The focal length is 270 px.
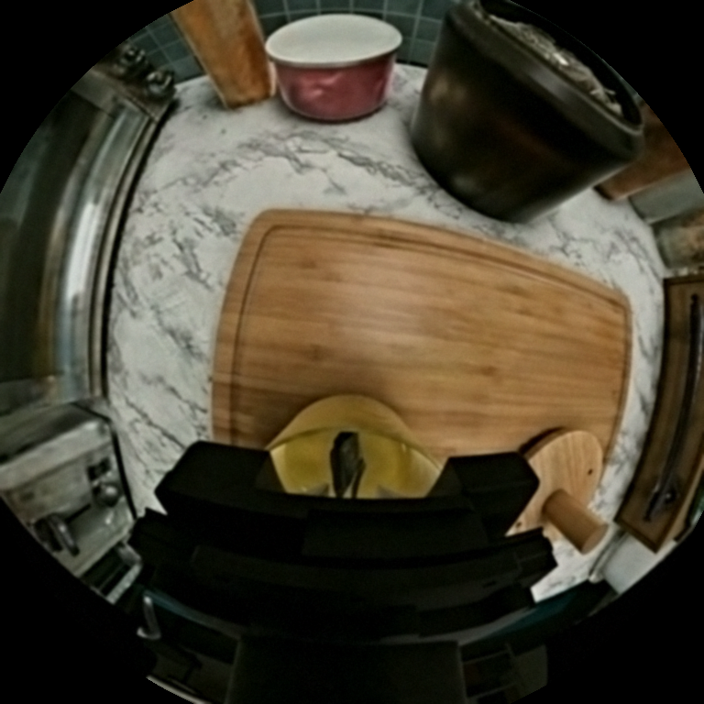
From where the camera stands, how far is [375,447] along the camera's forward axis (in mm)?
184

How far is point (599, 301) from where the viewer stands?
0.181 metres

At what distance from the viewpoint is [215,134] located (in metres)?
0.187

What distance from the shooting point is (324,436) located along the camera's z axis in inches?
7.20

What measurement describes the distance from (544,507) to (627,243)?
341 millimetres

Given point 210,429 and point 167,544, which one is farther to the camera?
point 210,429

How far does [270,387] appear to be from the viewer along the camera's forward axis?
185 millimetres

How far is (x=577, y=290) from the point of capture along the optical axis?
180 mm

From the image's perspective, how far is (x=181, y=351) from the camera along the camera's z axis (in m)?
0.203

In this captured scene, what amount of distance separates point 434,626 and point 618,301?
327 mm

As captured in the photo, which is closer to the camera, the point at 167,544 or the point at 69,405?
the point at 167,544

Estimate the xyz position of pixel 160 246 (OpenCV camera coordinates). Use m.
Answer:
(-0.184, -0.102, 0.196)

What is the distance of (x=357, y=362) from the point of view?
7.22 inches

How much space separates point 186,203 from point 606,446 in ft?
1.703

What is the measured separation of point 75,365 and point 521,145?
386 mm

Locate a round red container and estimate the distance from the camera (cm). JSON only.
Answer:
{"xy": [346, 98], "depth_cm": 15.1}

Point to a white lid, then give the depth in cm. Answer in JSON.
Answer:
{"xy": [346, 55], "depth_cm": 10.7}

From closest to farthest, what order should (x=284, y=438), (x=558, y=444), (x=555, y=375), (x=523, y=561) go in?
(x=523, y=561) → (x=284, y=438) → (x=558, y=444) → (x=555, y=375)

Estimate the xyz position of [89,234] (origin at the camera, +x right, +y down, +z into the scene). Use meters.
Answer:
(-0.246, -0.110, 0.143)
